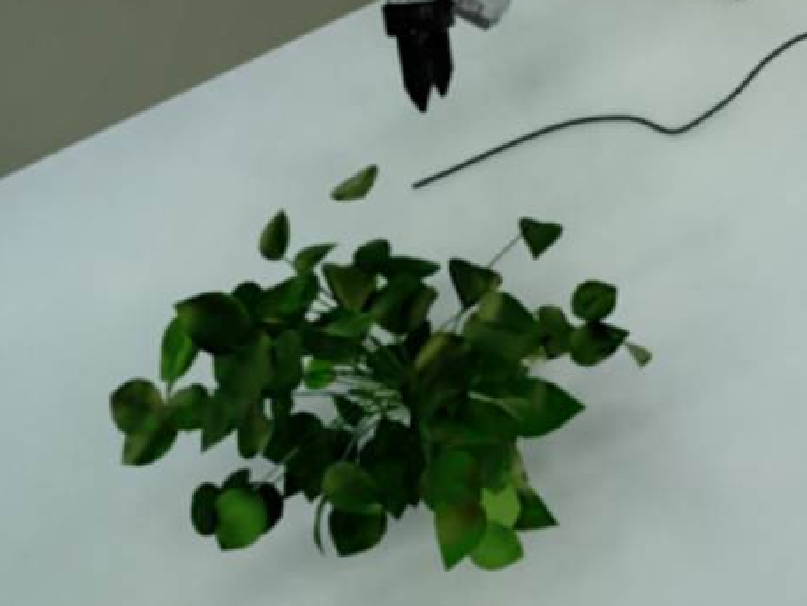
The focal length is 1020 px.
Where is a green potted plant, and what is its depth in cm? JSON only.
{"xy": [438, 384], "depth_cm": 71.1}
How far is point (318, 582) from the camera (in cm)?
95.7
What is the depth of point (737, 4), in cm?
114.2
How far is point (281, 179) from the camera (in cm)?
114.6
